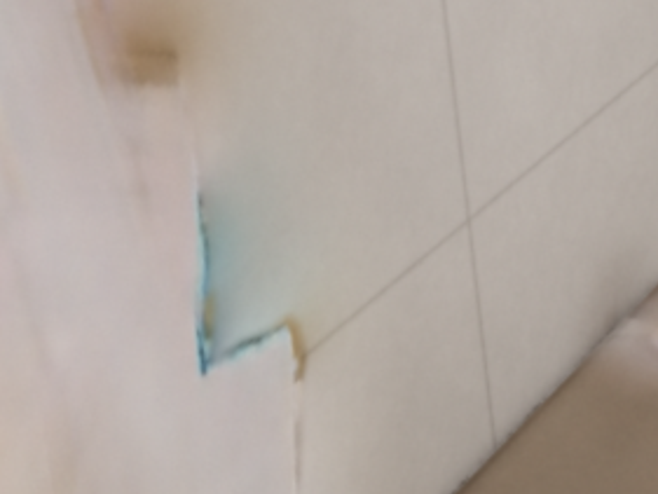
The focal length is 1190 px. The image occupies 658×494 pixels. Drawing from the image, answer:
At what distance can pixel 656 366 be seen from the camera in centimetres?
164.8

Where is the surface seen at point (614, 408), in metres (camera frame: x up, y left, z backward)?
(-0.207, -0.361, -1.587)

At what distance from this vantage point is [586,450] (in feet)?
5.008

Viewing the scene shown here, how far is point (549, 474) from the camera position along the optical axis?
149.9 cm

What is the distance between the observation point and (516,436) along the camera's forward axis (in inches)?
61.78

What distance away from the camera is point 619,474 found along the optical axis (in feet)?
4.868

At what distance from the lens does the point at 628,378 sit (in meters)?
1.636

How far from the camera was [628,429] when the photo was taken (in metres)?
1.549

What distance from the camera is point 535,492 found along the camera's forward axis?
1.475 metres

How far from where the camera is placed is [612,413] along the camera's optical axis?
158.0 centimetres
